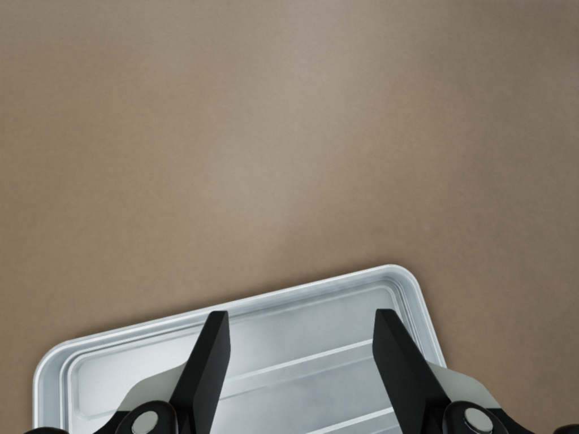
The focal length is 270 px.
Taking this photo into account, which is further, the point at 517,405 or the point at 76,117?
the point at 76,117

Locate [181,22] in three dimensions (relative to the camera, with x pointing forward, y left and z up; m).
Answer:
(0.240, 0.098, 0.175)

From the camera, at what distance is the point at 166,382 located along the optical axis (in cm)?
7.2

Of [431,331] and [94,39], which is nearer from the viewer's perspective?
[431,331]

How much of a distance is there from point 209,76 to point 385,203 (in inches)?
7.15

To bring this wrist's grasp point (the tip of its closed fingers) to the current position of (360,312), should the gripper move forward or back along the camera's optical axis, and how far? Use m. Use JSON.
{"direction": "forward", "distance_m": 0.079}

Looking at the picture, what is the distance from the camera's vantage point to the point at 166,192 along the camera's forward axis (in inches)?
7.81

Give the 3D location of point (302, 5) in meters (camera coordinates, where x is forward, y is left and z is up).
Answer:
(0.255, -0.012, 0.202)

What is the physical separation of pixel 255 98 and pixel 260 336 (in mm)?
186

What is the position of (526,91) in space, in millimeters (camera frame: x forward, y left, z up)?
(248, -220, 117)

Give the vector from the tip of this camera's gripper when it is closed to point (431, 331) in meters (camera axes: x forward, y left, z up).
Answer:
(0.065, -0.086, -0.031)

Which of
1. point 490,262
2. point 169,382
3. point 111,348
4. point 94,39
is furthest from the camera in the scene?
point 94,39

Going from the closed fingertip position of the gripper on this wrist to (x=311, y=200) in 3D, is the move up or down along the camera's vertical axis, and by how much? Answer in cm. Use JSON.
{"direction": "up", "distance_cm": 5.5}

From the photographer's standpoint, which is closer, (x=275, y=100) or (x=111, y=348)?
(x=111, y=348)

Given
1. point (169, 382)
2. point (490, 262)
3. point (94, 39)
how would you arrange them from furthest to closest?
point (94, 39)
point (490, 262)
point (169, 382)

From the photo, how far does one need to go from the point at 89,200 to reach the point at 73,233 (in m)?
0.03

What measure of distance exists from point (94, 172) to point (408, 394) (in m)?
0.23

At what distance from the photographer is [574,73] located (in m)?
0.26

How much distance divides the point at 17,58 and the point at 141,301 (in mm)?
228

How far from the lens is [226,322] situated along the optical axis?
98 millimetres

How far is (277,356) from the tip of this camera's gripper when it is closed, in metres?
0.08

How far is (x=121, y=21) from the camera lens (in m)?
0.24

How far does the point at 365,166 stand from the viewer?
216 mm

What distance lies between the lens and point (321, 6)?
0.843 feet

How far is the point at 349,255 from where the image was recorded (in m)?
0.20

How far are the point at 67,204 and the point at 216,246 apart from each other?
11.1 centimetres

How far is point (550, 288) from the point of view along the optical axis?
0.657ft
